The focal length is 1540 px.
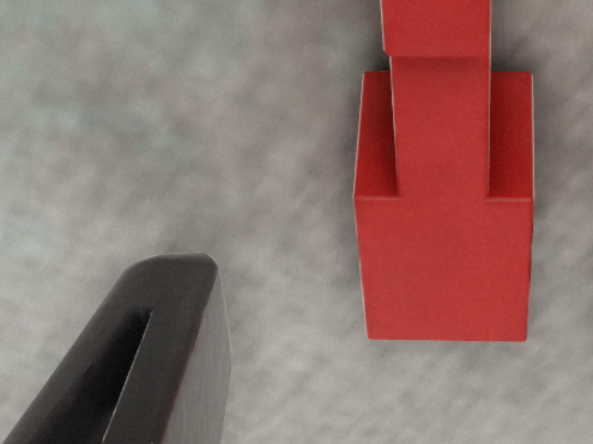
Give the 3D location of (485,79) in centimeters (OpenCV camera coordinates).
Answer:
(0.9, -0.7, 7.6)

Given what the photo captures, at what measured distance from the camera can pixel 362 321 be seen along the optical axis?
0.358 feet

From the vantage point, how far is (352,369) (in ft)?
0.370

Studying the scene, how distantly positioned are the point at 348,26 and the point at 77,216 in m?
0.025

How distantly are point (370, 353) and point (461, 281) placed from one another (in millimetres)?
23

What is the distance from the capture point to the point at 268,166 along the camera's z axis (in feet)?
0.326

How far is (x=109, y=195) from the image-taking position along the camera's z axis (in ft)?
0.339

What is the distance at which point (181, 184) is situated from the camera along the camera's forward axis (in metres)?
0.102

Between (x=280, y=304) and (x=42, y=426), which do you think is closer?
(x=42, y=426)

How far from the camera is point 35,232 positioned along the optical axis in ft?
0.351

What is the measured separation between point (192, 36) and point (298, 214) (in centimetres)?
1.6

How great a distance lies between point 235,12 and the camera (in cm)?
9.1

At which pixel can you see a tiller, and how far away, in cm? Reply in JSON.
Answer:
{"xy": [449, 274], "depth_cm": 8.9}

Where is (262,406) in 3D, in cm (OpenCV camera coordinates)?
(-0.3, 1.4, 11.7)

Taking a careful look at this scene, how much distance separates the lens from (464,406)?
0.115 meters

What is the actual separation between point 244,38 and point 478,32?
0.083 ft
